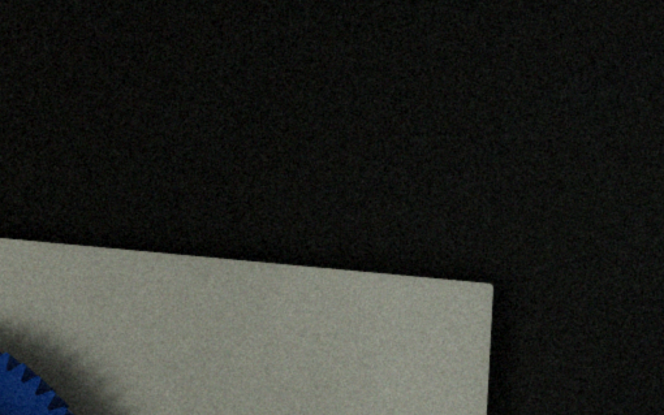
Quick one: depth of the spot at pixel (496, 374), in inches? The spot at pixel (496, 374) sits about 7.5 inches away.
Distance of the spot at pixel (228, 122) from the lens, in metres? That's 0.206 metres.
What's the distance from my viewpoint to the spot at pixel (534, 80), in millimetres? Somewhere near 210 millimetres.
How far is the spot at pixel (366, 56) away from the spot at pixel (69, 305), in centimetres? About 7.1 centimetres.
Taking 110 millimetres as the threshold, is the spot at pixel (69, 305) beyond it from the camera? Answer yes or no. Yes
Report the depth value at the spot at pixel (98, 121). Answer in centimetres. It's roughly 20.6 centimetres from the lens.
